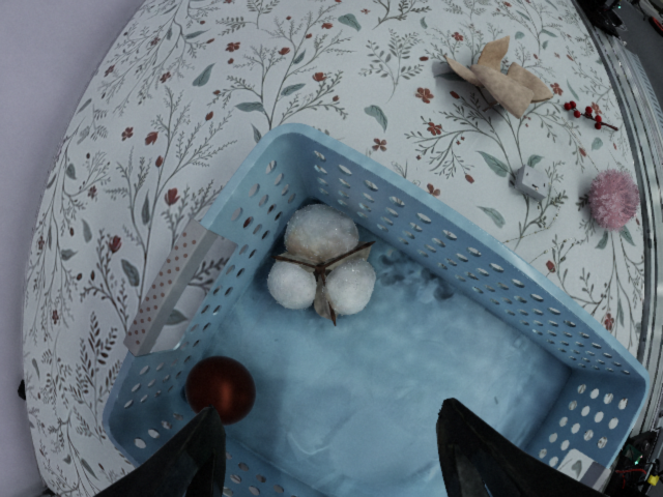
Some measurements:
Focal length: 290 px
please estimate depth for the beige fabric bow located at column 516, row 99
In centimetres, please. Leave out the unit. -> 17.3
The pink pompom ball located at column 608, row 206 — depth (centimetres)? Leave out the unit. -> 17.1
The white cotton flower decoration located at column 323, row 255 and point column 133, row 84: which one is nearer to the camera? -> white cotton flower decoration located at column 323, row 255
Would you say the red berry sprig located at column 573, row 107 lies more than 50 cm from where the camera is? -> Nope.
